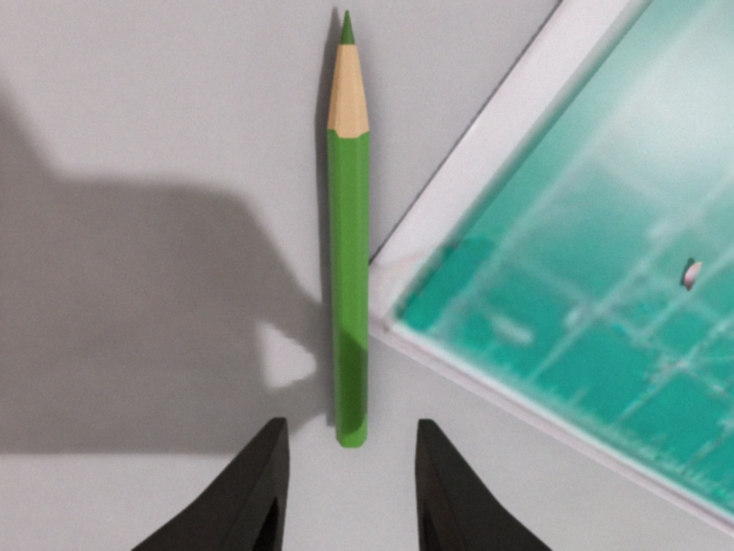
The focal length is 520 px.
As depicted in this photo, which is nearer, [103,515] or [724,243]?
[724,243]

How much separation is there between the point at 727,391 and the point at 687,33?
0.09 metres

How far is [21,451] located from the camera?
0.451 feet

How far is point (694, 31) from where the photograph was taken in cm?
9.2

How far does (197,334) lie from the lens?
122 mm

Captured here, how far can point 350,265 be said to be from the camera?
0.347 ft

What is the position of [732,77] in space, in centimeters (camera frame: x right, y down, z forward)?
(6.6, -3.6, 9.5)

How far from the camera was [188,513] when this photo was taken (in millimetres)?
69

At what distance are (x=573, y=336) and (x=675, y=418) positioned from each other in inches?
1.50

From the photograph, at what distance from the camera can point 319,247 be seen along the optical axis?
112 mm

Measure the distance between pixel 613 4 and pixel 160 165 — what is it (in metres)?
0.09

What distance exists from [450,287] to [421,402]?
0.03 meters

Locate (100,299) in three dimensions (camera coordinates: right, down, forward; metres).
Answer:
(-0.060, 0.005, 0.118)

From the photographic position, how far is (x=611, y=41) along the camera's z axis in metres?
0.09

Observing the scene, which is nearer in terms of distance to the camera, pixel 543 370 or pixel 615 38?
pixel 615 38

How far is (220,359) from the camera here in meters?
0.12

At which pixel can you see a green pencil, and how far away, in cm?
(346,273), 10.6 cm

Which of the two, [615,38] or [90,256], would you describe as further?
[90,256]
